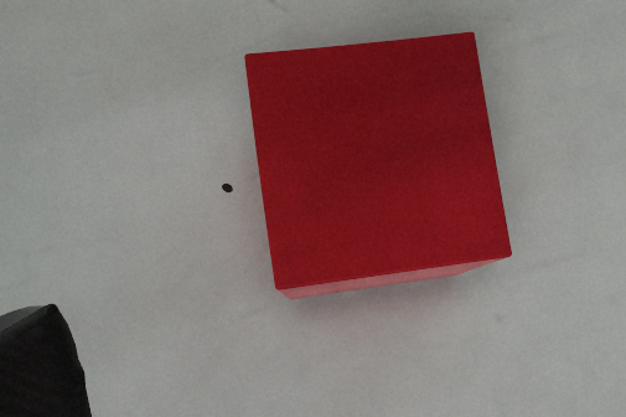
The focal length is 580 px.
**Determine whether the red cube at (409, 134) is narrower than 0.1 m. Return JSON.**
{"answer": true}

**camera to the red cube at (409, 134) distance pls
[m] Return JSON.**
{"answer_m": 0.122}

